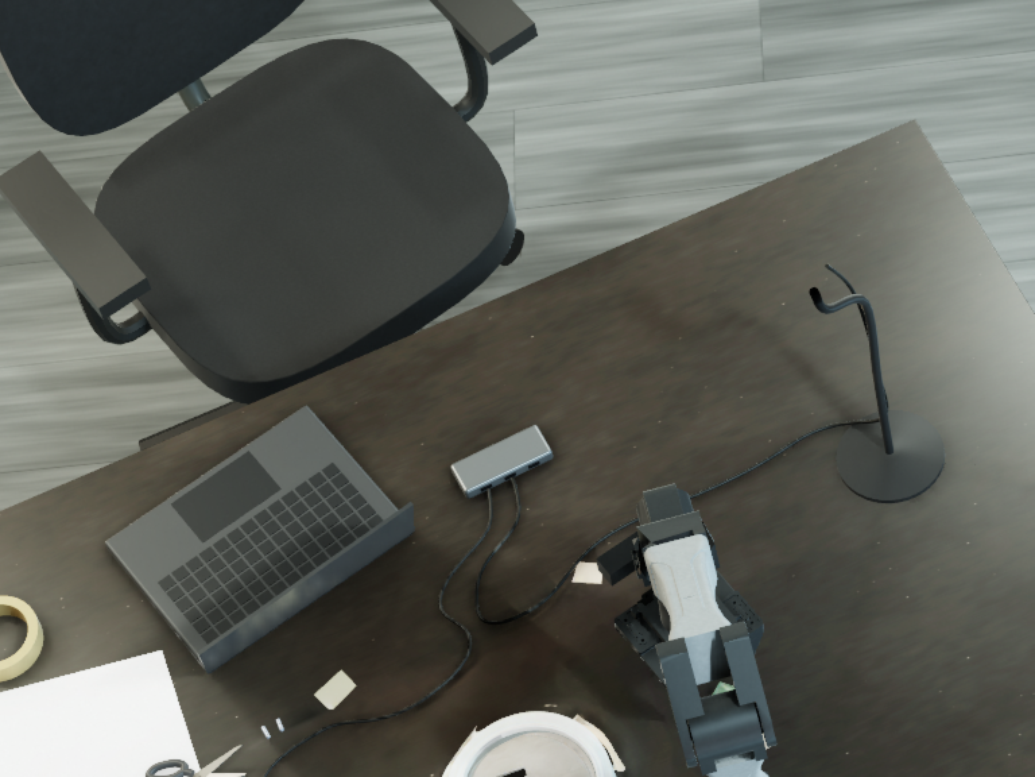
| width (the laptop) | 29 centimetres |
